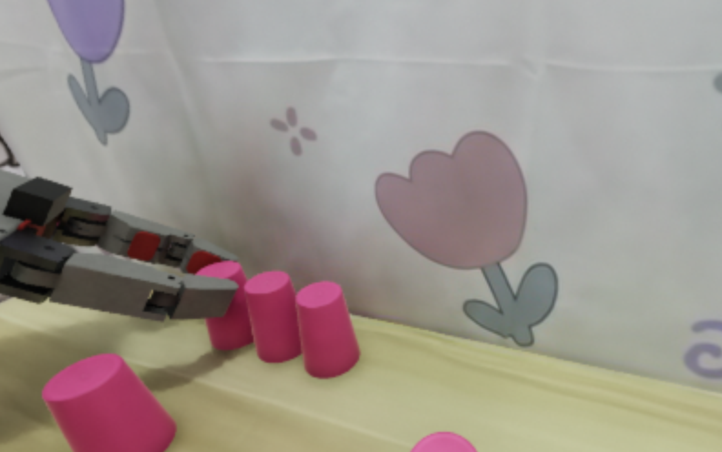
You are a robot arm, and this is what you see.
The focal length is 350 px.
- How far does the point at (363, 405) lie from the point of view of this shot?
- 0.323 m
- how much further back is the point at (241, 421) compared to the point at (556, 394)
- 0.056 m
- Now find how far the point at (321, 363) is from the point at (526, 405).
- 0.202 m
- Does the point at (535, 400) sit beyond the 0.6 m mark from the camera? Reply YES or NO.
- NO
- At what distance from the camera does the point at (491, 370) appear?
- 0.325 m
